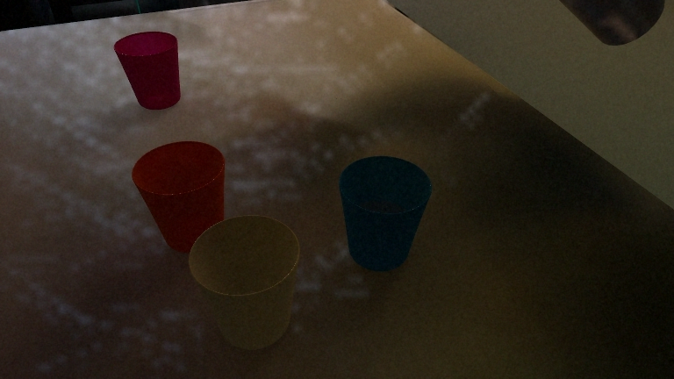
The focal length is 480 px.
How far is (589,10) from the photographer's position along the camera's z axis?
60.9cm

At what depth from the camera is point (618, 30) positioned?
2.050 ft

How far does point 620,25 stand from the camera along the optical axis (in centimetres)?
61.8

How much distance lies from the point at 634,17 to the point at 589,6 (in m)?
0.061

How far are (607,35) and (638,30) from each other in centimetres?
3.5

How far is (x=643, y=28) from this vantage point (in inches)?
24.34

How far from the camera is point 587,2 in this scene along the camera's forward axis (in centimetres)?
59.6

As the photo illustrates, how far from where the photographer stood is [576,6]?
61.1cm

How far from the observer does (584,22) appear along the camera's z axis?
641mm

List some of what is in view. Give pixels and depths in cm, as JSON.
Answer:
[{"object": "yellow plastic cup", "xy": [246, 277], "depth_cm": 41.1}, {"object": "orange plastic cup", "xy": [179, 191], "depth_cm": 48.1}, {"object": "blue plastic cup", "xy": [387, 184], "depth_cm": 45.8}, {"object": "pink plastic cup", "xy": [160, 75], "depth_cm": 62.5}]

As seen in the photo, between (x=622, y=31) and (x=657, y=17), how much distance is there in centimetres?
4.2

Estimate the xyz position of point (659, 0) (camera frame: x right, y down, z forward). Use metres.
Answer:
(0.406, -0.238, 0.609)

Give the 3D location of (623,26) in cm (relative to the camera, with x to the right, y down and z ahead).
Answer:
(36.7, -20.8, 61.9)

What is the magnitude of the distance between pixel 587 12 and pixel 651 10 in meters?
0.077

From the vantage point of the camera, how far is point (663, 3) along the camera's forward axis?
2.011 ft
